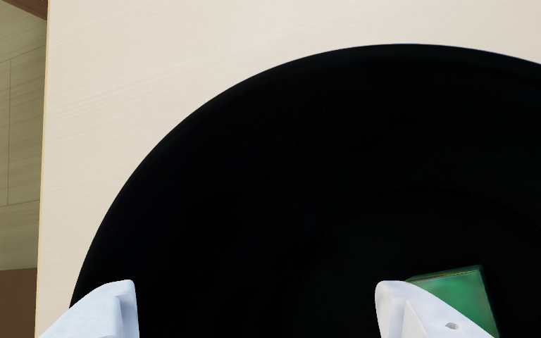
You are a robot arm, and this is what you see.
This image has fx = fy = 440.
Q: Starting from the current fingertip position, how should the arm move in the gripper frame to reach point (260,94), in centimeters?
A: Shift 0.4 cm to the left, 3.0 cm up and 1.7 cm forward.
Q: How far to go forward till I'm level with point (358,18), in centimeters?
A: About 10.6 cm.
Q: Relative to the TCP, is point (358,18) off to the right?
A: yes
Q: Point the gripper at point (358,18): going by the camera picture, up or down?
A: Nudge it up.
